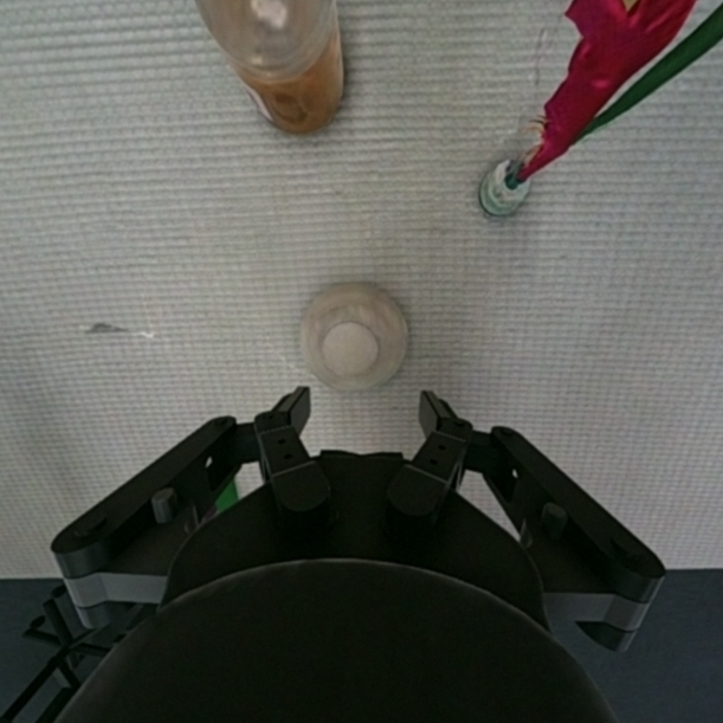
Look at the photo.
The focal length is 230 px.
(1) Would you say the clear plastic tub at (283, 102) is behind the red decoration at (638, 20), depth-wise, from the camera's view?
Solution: yes
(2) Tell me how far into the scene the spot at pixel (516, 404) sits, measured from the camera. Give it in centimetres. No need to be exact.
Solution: Close to 27 centimetres.
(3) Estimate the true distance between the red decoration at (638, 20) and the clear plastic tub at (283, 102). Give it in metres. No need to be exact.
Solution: That's roughly 0.19 metres.
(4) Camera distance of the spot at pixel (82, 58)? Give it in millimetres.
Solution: The depth is 201 millimetres.
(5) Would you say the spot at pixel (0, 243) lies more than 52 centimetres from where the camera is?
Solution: no
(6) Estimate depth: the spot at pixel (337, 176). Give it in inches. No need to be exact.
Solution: 8 inches.
